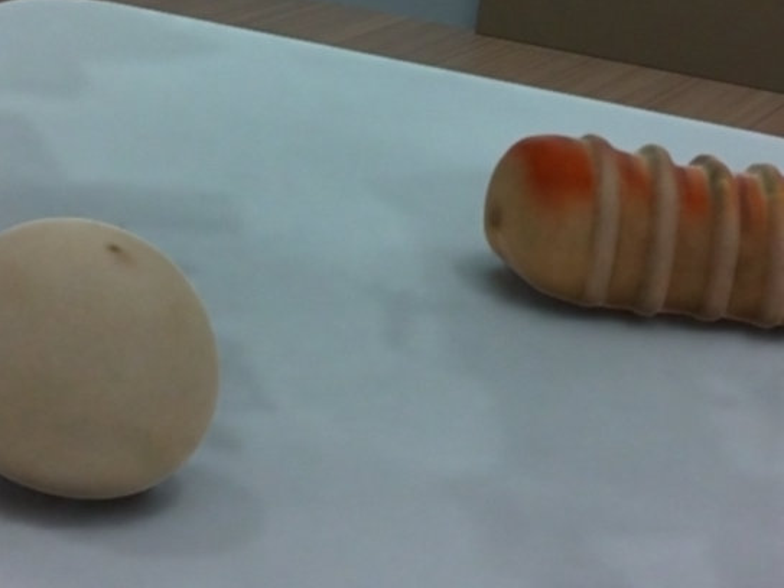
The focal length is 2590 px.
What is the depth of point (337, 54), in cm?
101.3
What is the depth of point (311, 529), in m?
0.530
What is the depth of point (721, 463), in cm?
60.0
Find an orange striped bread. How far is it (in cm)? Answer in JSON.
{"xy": [715, 237], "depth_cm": 69.8}
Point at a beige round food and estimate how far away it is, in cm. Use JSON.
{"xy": [13, 341], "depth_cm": 51.3}
